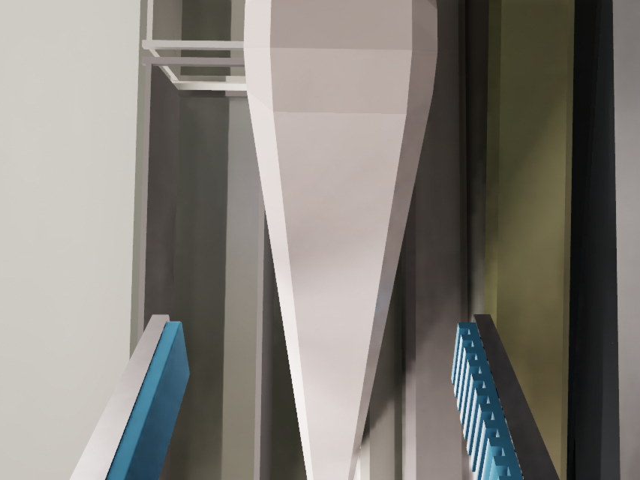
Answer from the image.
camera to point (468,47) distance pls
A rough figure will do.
29 cm.

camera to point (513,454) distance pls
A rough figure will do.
10 cm.

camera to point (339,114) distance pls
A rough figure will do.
9 cm.

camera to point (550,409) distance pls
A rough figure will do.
25 cm.

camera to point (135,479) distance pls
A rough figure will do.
11 cm.

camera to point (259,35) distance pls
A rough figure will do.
8 cm.

